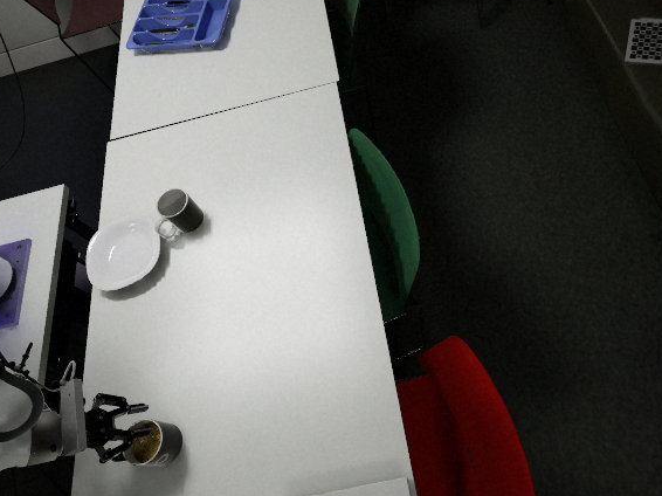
camera range gap the surface at (41, 479) over the blue cutlery tray near (206, 27): 0.3 meters
camera range gap the dark red chair near (102, 22) over the surface at (180, 232): 1.0 meters
camera range gap the surface at (83, 164) over the surface at (26, 221): 1.1 meters
distance from camera to the grey mug near (183, 214): 1.3 meters
the surface at (363, 270) distance to camera: 1.2 meters
distance from camera to the surface at (357, 267): 1.2 meters
the surface at (149, 472) camera depth: 1.1 meters
